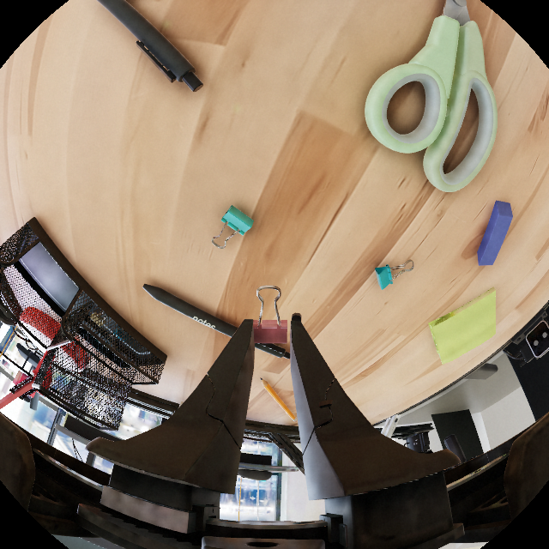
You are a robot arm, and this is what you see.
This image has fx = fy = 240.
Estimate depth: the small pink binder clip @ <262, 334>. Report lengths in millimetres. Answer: 99
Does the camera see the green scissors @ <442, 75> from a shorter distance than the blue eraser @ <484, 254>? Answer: yes
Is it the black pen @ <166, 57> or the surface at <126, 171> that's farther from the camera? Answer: surface at <126, 171>
